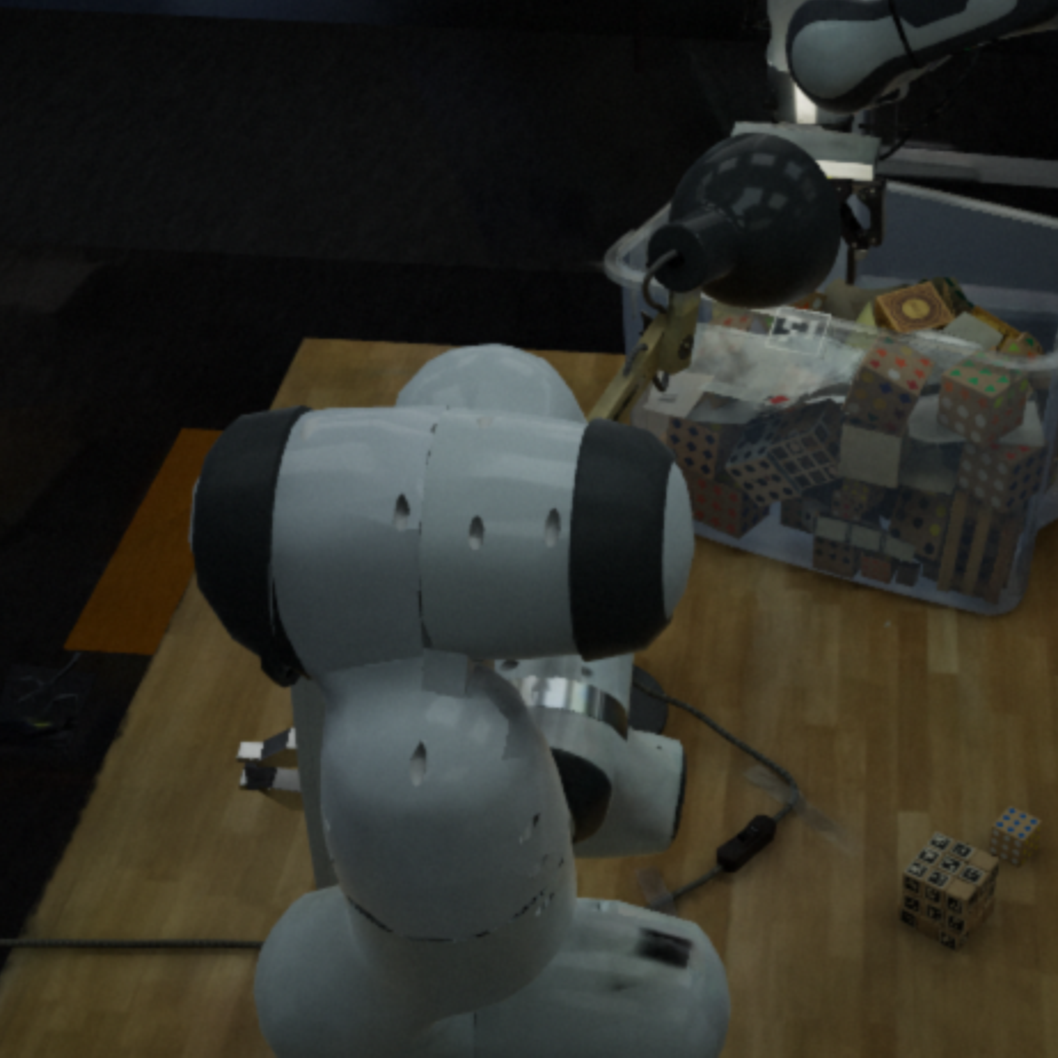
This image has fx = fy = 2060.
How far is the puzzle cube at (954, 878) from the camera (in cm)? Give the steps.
True span ≈ 7.9 cm
Opposite edges: (926, 936), (971, 845)
Span in pixels = √((971 − 926)² + (936 − 845)²) = 102 px
Depth = focal length × true span ÷ span in pixels = 2060 × 7.9 ÷ 102 = 159.5 cm
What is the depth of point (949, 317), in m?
1.999
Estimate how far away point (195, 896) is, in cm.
162.5
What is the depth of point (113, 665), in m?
3.010
